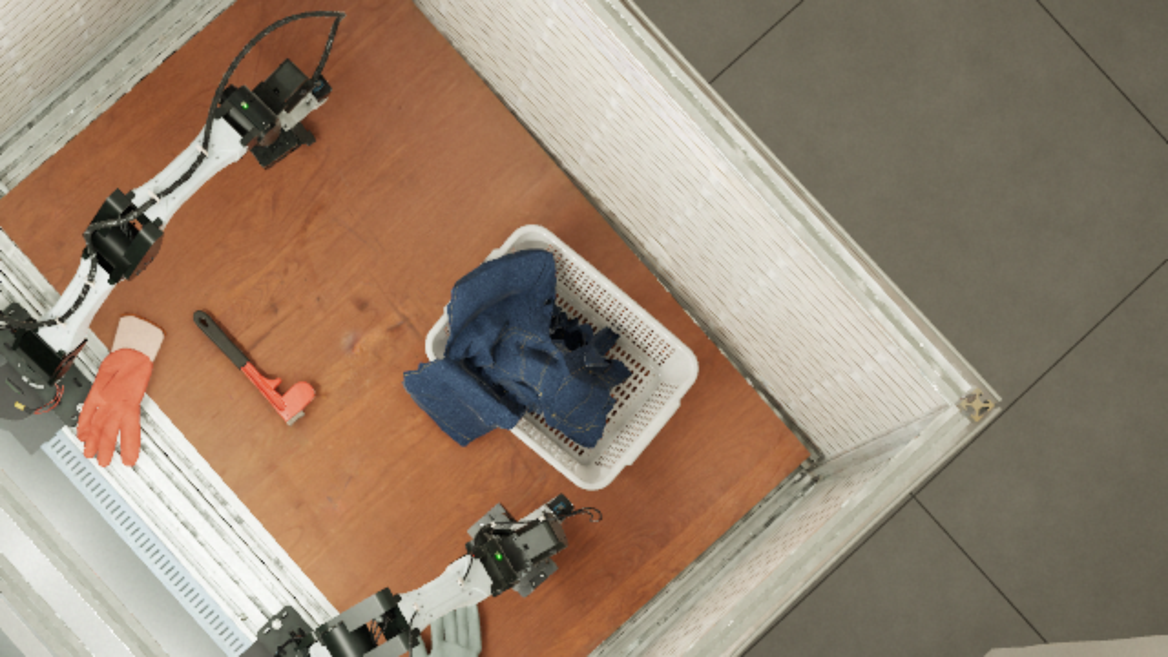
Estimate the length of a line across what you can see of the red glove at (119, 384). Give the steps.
Physical size ≈ 23.6 cm
Opposite edges: (102, 466), (135, 314)
Apparent size = √((135 − 102)² + (466 − 314)²) = 156 px
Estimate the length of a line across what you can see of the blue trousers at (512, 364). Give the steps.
Physical size ≈ 29.9 cm
Opposite edges: (452, 289), (576, 443)
Apparent size = √((576 − 452)² + (443 − 289)²) = 198 px
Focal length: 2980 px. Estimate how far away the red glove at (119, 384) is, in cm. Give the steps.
Distance = focal length × physical size / apparent size = 2980 × 23.6 / 156 = 450.8 cm
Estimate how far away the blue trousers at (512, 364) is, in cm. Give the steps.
Distance = focal length × physical size / apparent size = 2980 × 29.9 / 198 = 450.0 cm
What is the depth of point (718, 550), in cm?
457.4
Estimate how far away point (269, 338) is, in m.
4.496
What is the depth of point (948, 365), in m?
3.568
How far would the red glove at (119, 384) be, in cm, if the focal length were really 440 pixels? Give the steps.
Distance = focal length × physical size / apparent size = 440 × 23.6 / 156 = 66.6 cm
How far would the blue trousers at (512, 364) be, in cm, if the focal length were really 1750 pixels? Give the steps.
Distance = focal length × physical size / apparent size = 1750 × 29.9 / 198 = 264.3 cm
